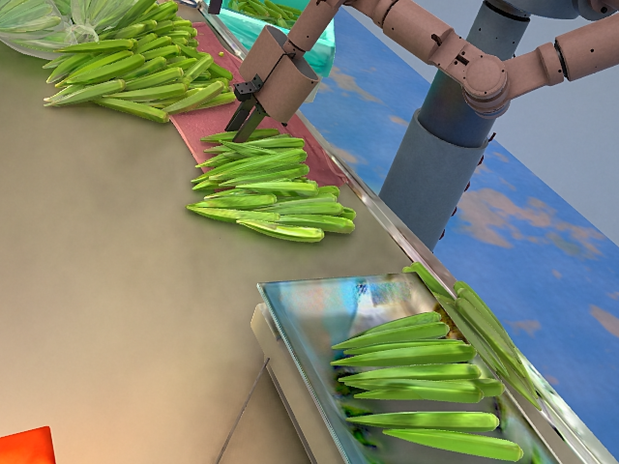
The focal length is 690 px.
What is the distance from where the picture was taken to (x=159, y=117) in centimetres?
124.5

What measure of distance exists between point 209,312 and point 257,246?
172 mm

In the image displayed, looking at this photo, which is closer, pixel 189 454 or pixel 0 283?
pixel 189 454

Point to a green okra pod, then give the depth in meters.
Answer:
(118,104), 1.237 meters

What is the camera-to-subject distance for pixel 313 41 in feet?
3.76

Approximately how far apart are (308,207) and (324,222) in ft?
0.12

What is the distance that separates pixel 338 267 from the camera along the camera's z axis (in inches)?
42.23

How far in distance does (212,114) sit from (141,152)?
214 millimetres

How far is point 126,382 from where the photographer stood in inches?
30.98

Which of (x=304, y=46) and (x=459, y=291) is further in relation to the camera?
(x=304, y=46)

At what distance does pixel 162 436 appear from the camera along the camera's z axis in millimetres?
745

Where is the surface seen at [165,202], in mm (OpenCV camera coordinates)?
(-223, -46, 1074)

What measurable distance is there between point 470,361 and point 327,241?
36.9 centimetres

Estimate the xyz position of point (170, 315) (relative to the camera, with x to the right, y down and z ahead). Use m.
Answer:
(-0.178, 0.107, 0.888)

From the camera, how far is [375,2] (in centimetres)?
111.4

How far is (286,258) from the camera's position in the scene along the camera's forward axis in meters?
1.05

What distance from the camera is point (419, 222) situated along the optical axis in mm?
1569
